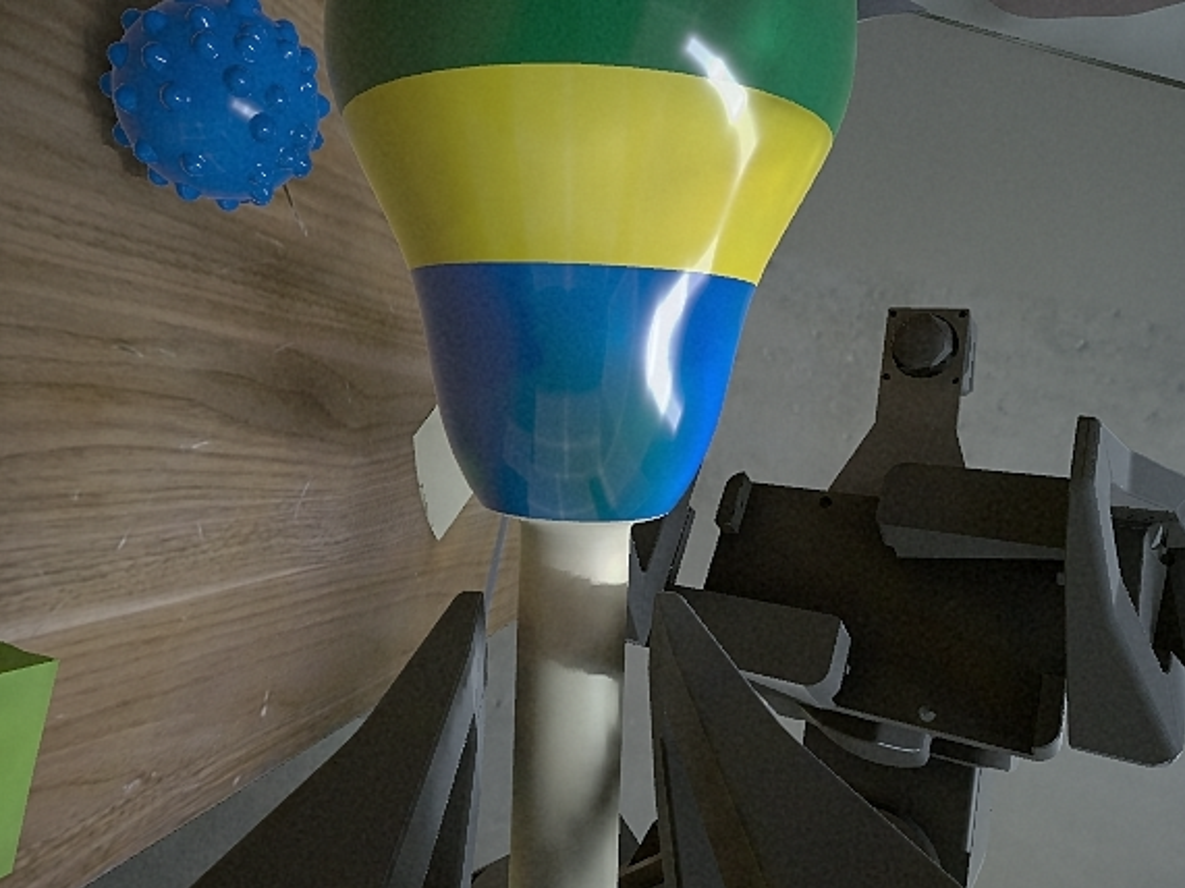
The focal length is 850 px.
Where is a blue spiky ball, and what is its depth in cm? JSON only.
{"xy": [181, 100], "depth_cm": 23.0}
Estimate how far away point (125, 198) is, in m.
0.268
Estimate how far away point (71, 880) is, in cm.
31.4
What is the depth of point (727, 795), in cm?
6.9
